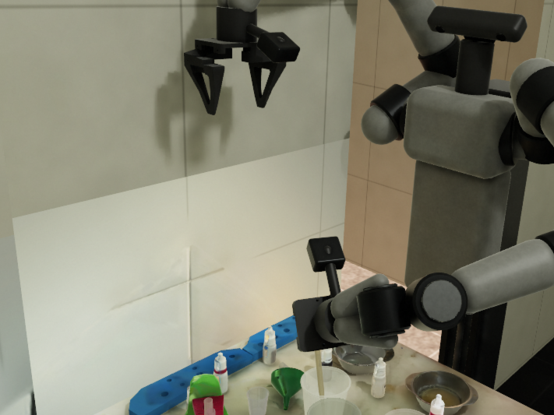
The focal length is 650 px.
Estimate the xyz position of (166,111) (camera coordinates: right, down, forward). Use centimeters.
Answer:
(-16.4, -14.4, 99.7)

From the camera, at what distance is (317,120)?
4.041ft

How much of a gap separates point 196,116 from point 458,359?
0.78m

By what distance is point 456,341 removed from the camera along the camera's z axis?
53.53 inches

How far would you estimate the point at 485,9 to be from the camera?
2.41m

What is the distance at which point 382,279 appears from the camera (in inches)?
29.42

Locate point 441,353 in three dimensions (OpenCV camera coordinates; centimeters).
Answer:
(36.2, 32.2, 139.9)

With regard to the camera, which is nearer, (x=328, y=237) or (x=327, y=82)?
(x=328, y=237)

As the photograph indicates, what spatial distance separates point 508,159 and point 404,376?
0.40 m

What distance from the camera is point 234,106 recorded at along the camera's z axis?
3.557ft

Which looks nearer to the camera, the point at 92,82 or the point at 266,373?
the point at 92,82

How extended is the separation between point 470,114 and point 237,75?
0.39 meters

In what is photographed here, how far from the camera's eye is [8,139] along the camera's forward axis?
0.85 metres

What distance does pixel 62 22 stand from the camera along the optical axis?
85.5 centimetres

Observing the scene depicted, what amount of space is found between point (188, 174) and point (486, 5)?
1.79m

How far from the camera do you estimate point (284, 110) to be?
3.818ft

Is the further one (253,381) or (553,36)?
(553,36)

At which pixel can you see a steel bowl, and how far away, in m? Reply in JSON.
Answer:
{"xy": [454, 391], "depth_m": 1.005}
